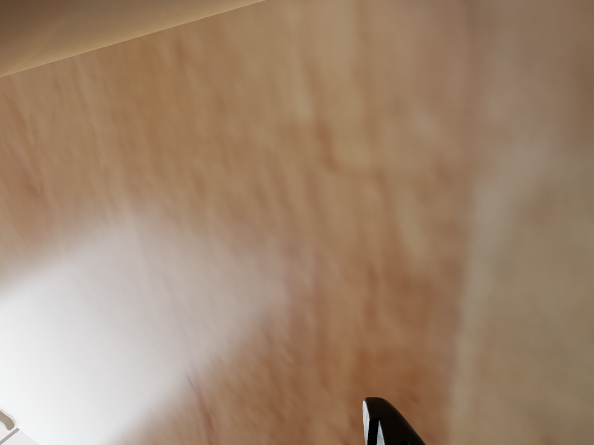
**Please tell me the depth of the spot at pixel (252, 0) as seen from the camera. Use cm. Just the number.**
5.1

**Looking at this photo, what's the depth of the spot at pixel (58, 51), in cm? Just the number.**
3.4

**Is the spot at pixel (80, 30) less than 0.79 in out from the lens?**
No.

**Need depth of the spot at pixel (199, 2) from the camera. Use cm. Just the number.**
4.0

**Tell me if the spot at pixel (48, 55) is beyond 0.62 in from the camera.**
Yes.

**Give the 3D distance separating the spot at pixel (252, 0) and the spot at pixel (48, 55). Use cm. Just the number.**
2.4

